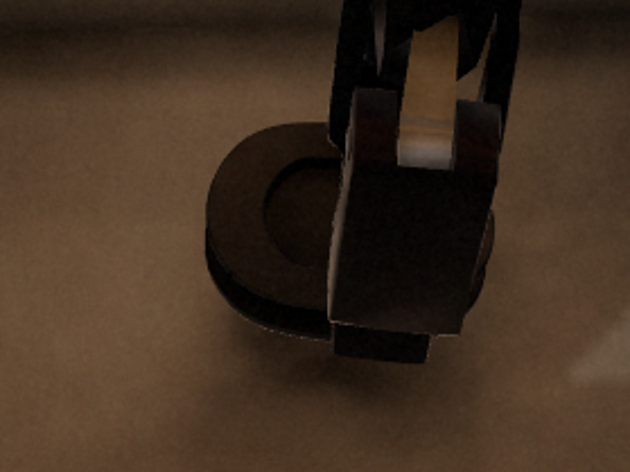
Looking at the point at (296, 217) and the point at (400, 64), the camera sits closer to the point at (400, 64).
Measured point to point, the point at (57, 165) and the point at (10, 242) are 0.029 m apart.
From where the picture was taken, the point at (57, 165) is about 0.582 m away.
